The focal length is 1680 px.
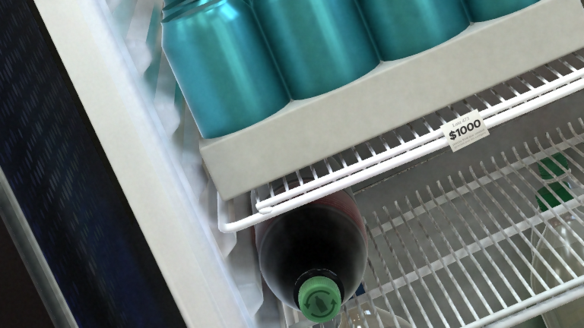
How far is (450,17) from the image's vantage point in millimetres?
1111

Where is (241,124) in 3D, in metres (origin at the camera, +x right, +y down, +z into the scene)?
(-0.033, -0.026, 1.111)

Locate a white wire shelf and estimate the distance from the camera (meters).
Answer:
(418, 211), 1.432 meters

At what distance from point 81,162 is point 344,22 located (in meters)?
0.426

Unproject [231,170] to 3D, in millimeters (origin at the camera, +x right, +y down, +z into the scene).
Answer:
(-40, 4, 1114)

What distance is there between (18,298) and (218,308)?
0.425 ft

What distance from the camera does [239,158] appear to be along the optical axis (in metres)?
1.112

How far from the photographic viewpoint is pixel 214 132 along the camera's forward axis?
3.675 ft

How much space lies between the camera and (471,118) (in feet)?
3.570

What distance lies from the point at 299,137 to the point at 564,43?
0.610ft

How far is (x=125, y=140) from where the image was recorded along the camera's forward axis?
3.492 feet

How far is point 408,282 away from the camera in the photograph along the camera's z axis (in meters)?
1.266

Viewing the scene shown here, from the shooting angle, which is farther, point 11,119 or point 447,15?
point 11,119

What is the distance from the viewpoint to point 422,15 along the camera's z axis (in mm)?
1103

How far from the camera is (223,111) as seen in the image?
3.642 ft

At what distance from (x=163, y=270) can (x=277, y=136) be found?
117 millimetres

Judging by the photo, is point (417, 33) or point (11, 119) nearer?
point (417, 33)

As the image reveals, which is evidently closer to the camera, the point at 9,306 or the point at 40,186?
the point at 9,306
